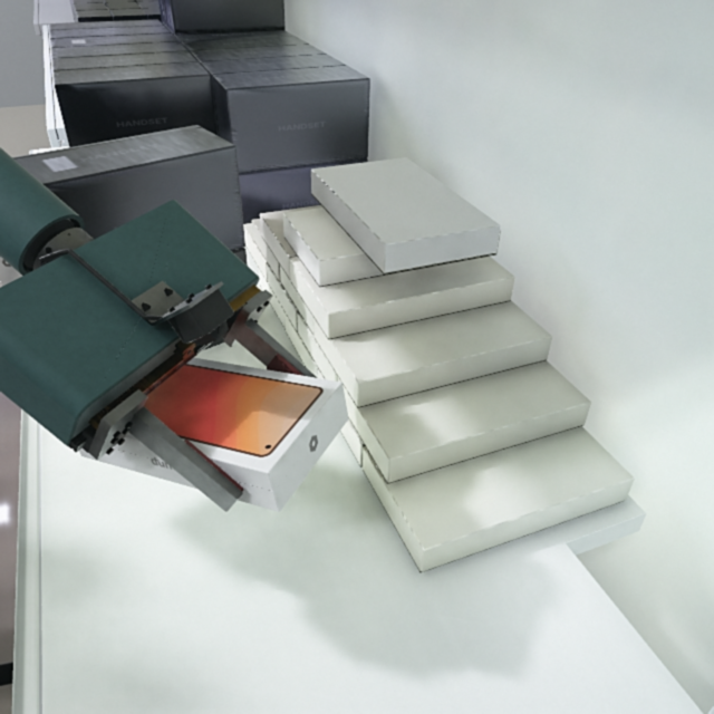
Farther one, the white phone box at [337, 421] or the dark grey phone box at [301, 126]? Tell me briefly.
The dark grey phone box, by depth.
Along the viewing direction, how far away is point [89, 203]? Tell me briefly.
Approximately 49.6 centimetres.
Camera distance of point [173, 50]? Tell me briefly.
87.5 centimetres from the camera.
